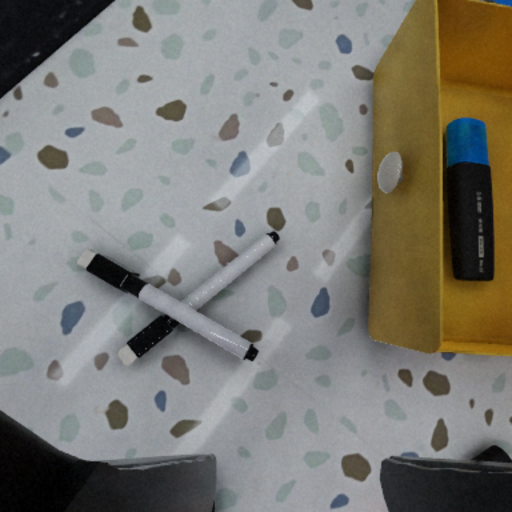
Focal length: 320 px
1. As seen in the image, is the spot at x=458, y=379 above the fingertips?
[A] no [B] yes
B
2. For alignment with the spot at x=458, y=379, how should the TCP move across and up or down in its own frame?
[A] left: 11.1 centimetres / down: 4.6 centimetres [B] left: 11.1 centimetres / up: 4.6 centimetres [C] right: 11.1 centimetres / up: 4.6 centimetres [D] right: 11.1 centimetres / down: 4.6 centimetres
D
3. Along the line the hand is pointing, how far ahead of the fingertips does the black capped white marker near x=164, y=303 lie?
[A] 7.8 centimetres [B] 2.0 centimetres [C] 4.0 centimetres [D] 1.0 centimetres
A
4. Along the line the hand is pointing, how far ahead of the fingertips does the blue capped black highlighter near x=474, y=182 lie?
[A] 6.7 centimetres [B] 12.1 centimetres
B
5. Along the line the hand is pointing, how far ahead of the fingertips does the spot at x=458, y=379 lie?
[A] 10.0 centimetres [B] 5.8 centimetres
A
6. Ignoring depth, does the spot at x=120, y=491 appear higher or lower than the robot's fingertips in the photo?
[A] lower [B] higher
A
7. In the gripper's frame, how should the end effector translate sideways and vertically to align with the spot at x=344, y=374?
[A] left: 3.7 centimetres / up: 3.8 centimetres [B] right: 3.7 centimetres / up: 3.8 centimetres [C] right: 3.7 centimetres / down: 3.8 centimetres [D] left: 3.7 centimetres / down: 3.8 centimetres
C
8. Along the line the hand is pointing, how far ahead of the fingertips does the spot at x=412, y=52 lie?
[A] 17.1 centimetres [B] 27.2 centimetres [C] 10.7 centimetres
C
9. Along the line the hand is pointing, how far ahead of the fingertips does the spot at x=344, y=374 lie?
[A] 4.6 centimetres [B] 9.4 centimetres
B
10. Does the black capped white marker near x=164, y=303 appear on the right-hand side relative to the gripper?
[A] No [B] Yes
A
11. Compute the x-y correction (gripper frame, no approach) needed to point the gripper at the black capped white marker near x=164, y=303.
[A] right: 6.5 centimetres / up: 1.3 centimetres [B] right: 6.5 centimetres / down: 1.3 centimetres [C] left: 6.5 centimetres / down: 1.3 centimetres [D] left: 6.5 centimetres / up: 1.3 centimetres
D
